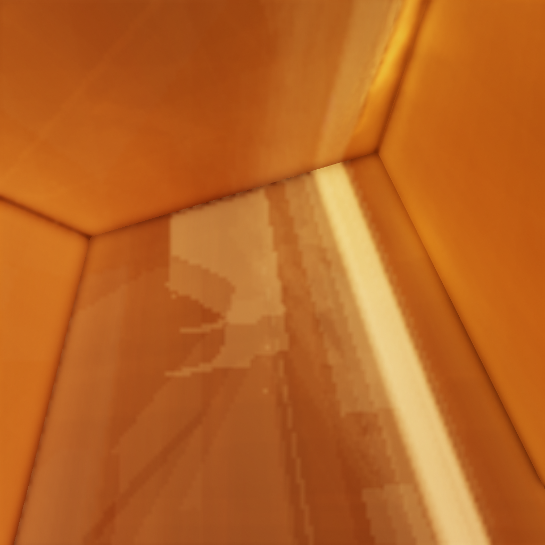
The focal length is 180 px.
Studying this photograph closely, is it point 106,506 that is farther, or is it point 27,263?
point 27,263

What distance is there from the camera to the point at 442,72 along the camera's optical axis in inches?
2.54

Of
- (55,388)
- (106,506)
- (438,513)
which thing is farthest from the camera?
(55,388)

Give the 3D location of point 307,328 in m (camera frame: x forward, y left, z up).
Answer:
(0.092, -0.018, -0.028)

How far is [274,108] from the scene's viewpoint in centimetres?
8.8

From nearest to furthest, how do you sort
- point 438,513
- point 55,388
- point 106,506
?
point 438,513 < point 106,506 < point 55,388

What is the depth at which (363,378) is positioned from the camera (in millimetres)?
80

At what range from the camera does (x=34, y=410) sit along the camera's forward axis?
4.14 inches

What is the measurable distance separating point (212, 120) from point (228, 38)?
0.028 metres

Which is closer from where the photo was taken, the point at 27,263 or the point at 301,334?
the point at 301,334

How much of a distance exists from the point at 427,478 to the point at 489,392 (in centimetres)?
3.9

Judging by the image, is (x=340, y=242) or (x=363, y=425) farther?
(x=340, y=242)

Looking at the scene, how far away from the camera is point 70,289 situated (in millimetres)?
132

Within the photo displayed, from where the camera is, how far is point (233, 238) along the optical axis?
0.120m

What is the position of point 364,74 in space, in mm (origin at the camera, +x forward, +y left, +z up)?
(81, -40, 87)

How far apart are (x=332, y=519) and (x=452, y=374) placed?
7.2 cm

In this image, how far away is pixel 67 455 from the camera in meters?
0.098

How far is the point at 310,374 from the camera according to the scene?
85 mm

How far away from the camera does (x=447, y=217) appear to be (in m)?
0.075

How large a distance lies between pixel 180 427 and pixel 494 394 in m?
0.134

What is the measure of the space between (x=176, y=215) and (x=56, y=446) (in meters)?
0.151

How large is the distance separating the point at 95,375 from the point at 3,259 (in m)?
0.085

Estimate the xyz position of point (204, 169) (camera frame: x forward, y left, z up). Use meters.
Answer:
(0.111, 0.042, 0.063)
